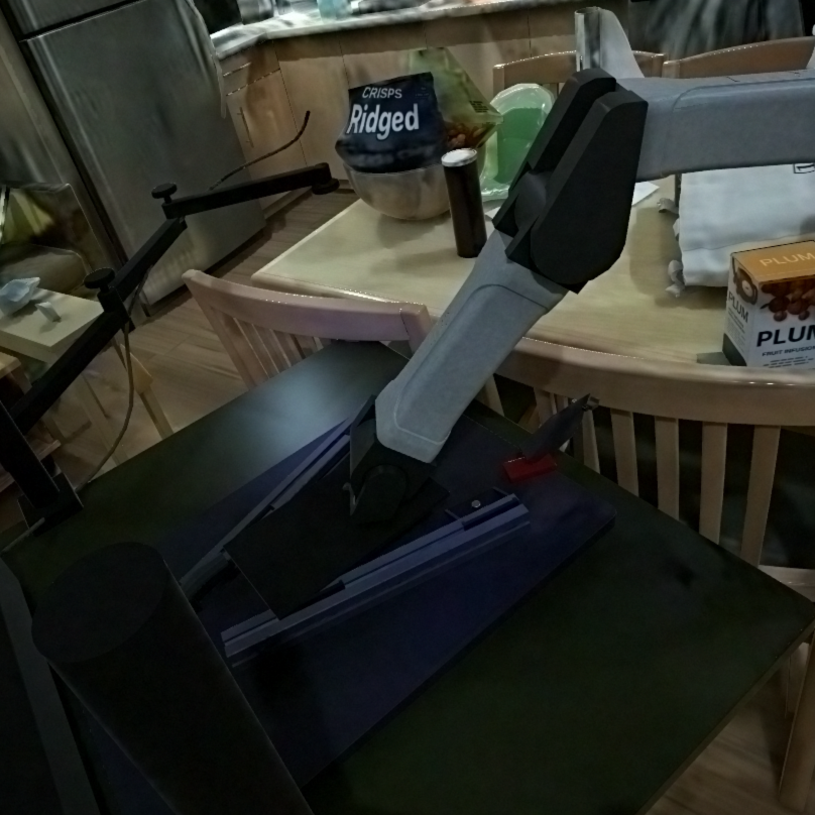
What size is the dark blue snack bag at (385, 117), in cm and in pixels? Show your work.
True size ~ 15.4 cm
Endpoints: (377, 81), (398, 172)
Size in the image = sqrt((398 - 377)**2 + (172 - 81)**2) = 93 px
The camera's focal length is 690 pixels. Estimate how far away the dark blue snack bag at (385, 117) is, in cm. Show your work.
Distance from the camera = focal length * true size / size in the image = 690 * 15.4 / 93 = 114.3 cm
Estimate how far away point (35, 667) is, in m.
0.582
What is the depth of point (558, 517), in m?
0.620
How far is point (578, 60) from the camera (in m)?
1.257
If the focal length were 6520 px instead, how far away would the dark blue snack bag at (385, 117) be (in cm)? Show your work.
Distance from the camera = focal length * true size / size in the image = 6520 * 15.4 / 93 = 1079.7 cm
